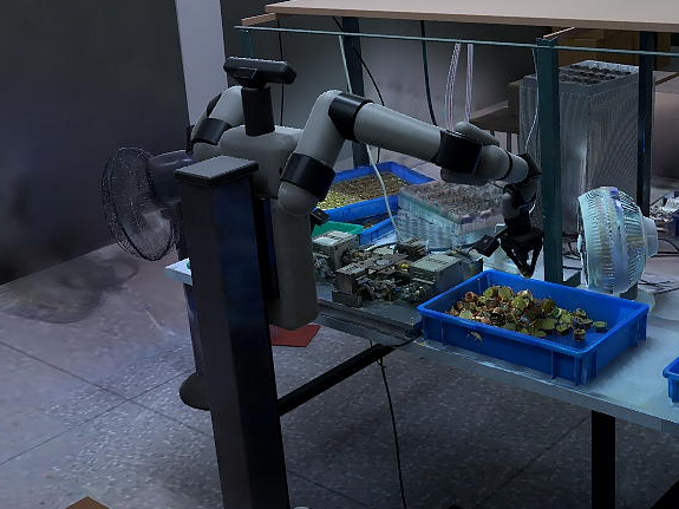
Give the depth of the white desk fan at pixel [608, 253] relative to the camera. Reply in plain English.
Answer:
Looks like 2.31 m.
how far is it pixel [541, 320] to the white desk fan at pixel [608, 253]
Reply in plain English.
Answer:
About 0.21 m, straight-line.
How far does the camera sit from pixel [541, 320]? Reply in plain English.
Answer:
Roughly 2.34 m.
